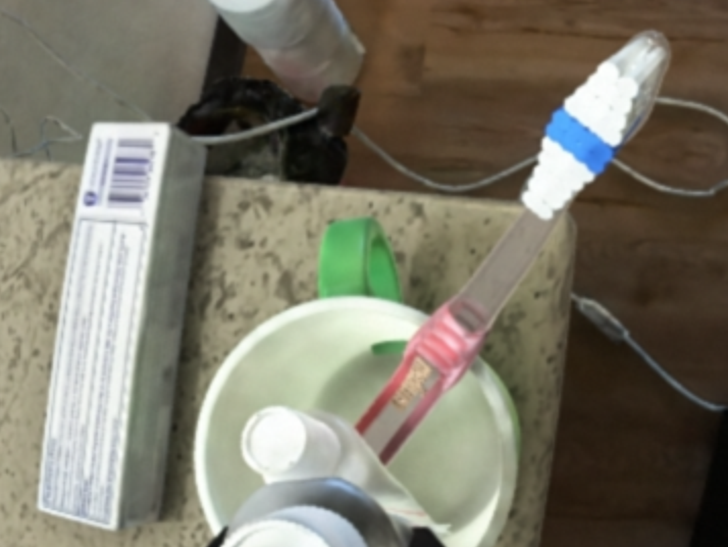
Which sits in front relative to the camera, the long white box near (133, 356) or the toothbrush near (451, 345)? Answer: The toothbrush
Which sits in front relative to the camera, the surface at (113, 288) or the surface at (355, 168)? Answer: The surface at (113, 288)
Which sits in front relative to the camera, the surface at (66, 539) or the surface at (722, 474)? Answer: The surface at (66, 539)
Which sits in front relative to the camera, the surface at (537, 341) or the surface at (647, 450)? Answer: The surface at (537, 341)
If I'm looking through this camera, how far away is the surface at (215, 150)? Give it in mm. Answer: 986 mm
